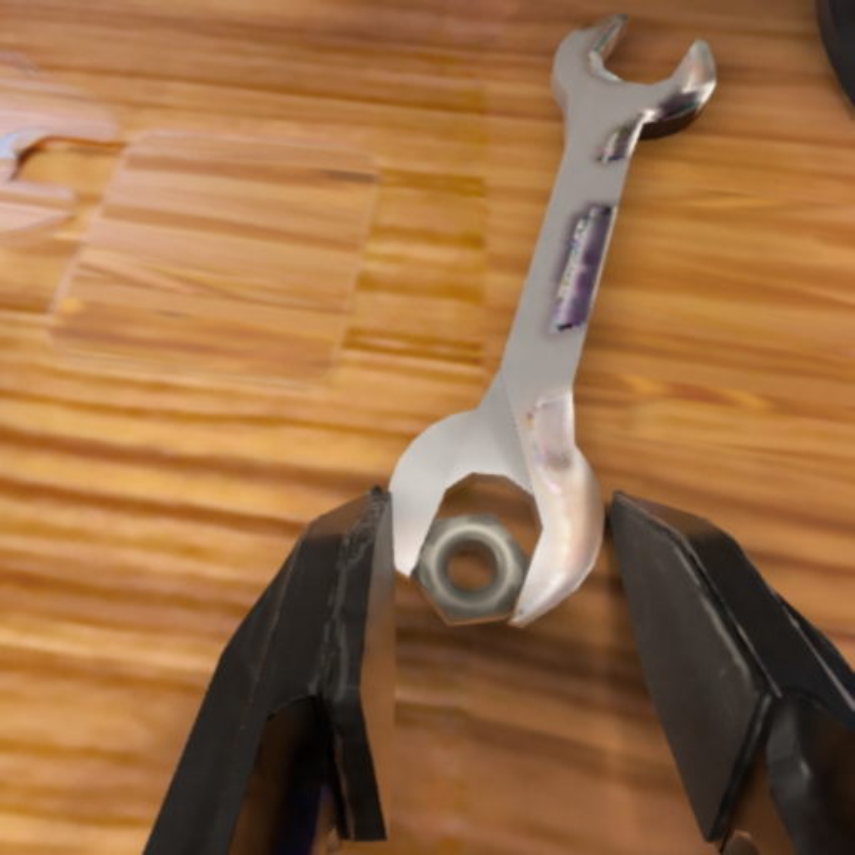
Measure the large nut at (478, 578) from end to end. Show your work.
True span ≈ 2.0 cm
Edges: (435, 521), (507, 617)
Span in pixels = sqrt((507 - 435)^2 + (617 - 521)^2) = 120 px
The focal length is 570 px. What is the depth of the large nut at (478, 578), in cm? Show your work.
Depth = focal length * true span / span in pixels = 570 * 2.0 / 120 = 9.5 cm
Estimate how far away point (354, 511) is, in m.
0.093
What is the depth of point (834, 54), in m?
0.154
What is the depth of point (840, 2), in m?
0.156
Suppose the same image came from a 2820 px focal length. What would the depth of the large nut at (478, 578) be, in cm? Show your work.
Depth = focal length * true span / span in pixels = 2820 * 2.0 / 120 = 47.0 cm
